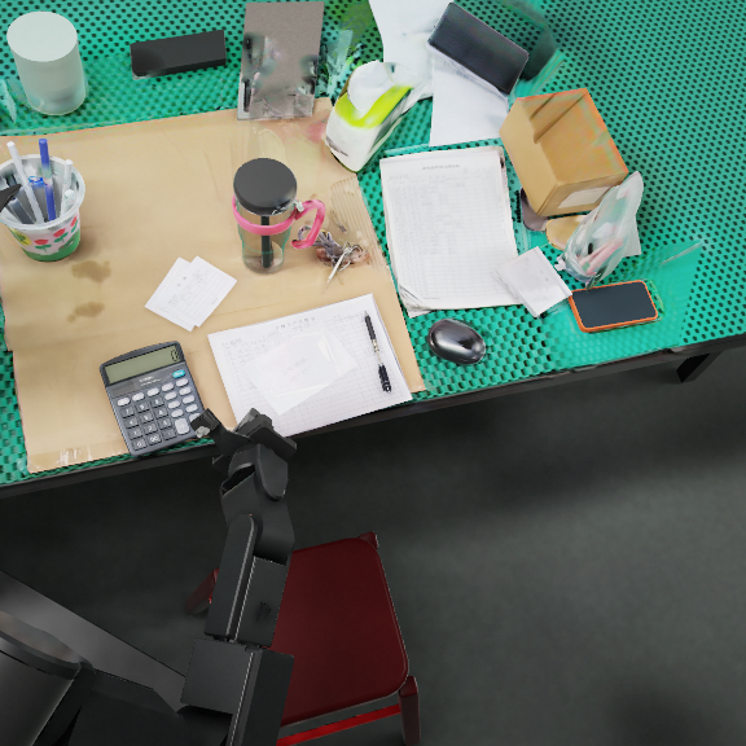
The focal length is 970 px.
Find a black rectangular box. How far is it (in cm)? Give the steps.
Pixel: (181, 52)
Edges: (130, 62), (225, 47)
Apparent span = √((225 − 130)² + (62 − 47)²) = 96 px
Actual span ≈ 16.5 cm
Distance = focal length × actual span ÷ apparent span = 970 × 16.5 ÷ 96 = 166.7 cm
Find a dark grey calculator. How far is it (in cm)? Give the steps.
Pixel: (148, 396)
Edges: (136, 349), (172, 445)
Apparent span = √((172 − 136)² + (445 − 349)²) = 103 px
Actual span ≈ 15.1 cm
Distance = focal length × actual span ÷ apparent span = 970 × 15.1 ÷ 103 = 142.2 cm
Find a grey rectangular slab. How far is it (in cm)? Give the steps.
Pixel: (285, 60)
Edges: (241, 58), (318, 64)
Apparent span = √((318 − 241)² + (64 − 58)²) = 77 px
Actual span ≈ 13.7 cm
Distance = focal length × actual span ÷ apparent span = 970 × 13.7 ÷ 77 = 172.6 cm
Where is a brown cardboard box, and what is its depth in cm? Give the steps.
Pixel: (564, 179)
Edges: (533, 96), (590, 209)
Apparent span = √((590 − 533)² + (209 − 96)²) = 127 px
Actual span ≈ 22.3 cm
Distance = focal length × actual span ÷ apparent span = 970 × 22.3 ÷ 127 = 170.3 cm
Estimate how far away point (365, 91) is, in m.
1.643
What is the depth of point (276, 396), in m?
1.455
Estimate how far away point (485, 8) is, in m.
1.912
